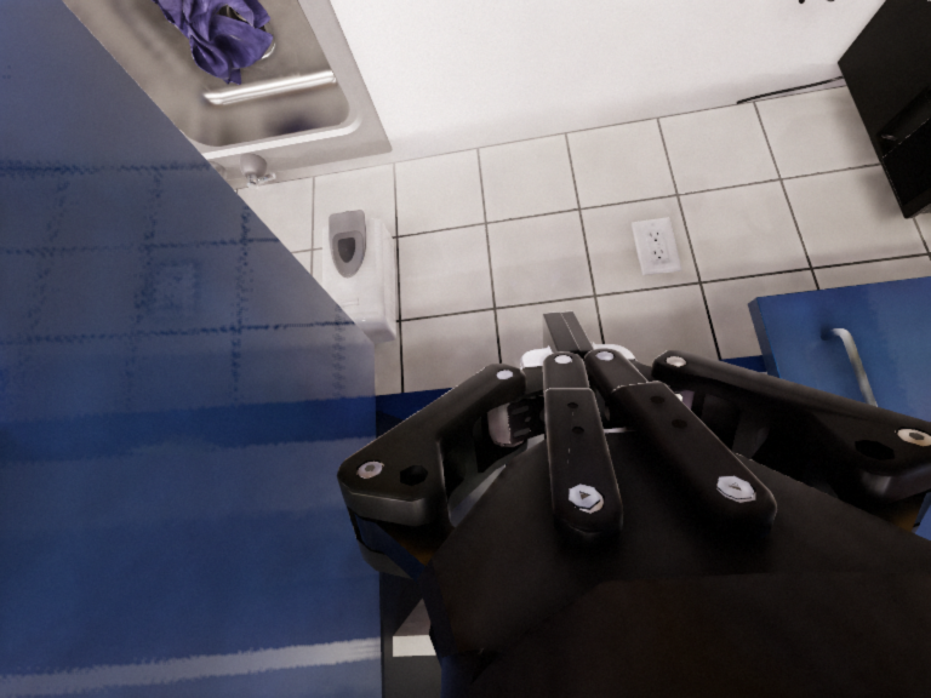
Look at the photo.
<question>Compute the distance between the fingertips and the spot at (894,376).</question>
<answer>Around 0.435 metres, I'd say.</answer>
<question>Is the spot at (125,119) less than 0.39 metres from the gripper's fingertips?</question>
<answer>Yes</answer>
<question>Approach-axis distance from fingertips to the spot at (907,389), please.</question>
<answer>Approx. 0.188 metres.</answer>
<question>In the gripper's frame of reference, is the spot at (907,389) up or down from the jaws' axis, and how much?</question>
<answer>A correction of 0.140 metres down.</answer>
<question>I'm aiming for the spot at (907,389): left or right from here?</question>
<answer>Right, I think.</answer>
